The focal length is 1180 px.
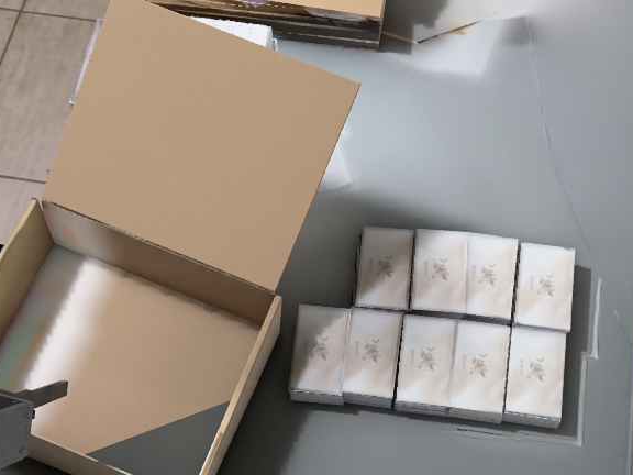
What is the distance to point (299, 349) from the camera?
1.128 m

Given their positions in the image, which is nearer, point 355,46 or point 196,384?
point 196,384

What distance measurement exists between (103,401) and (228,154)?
26.8cm

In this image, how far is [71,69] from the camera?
2.478 m

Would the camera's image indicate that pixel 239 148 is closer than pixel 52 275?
Yes

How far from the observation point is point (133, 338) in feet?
3.795

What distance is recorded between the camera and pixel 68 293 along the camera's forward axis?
46.22 inches

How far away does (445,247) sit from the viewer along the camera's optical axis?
1.174 meters

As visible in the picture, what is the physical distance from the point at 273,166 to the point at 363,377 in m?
0.216

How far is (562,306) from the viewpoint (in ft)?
3.746

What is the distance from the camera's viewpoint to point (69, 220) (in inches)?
44.65

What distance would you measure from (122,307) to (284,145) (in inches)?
9.49

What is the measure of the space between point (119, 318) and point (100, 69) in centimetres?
24.5

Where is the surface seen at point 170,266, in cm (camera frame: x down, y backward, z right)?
(2.8, -113.1, -14.0)

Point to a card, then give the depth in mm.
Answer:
[320, 368], 1118 mm

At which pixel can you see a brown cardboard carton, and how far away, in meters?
(67, 282), 1.179 meters

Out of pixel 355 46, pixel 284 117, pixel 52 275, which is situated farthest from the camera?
pixel 355 46

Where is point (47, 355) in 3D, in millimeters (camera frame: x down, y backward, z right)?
(115, -1148, -262)

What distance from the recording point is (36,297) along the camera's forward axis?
3.843 ft
